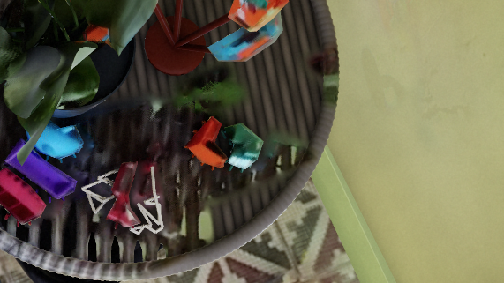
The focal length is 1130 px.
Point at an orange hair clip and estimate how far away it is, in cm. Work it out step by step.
Position in the image: (196, 145)
Opposite edges: (195, 130), (226, 158)
Span in pixels = √((226 − 195)² + (158 − 130)²) = 42 px
Actual span ≈ 4.7 cm
Distance = focal length × actual span / span in pixels = 1130 × 4.7 / 42 = 126.5 cm
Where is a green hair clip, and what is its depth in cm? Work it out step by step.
Position in the image: (241, 136)
Opposite edges: (240, 123), (246, 168)
Span in pixels = √((246 − 240)² + (168 − 123)²) = 45 px
Actual span ≈ 5.1 cm
Distance = focal length × actual span / span in pixels = 1130 × 5.1 / 45 = 128.1 cm
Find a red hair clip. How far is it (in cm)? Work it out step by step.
Position in the image: (5, 193)
Opposite edges: (3, 207), (29, 184)
Span in pixels = √((29 − 3)² + (207 − 184)²) = 35 px
Actual span ≈ 3.7 cm
Distance = focal length × actual span / span in pixels = 1130 × 3.7 / 35 = 119.5 cm
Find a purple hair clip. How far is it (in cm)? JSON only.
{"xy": [57, 180], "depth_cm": 122.5}
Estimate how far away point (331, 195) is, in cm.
173.1
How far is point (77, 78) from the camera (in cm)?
113.8
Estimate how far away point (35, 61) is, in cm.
106.7
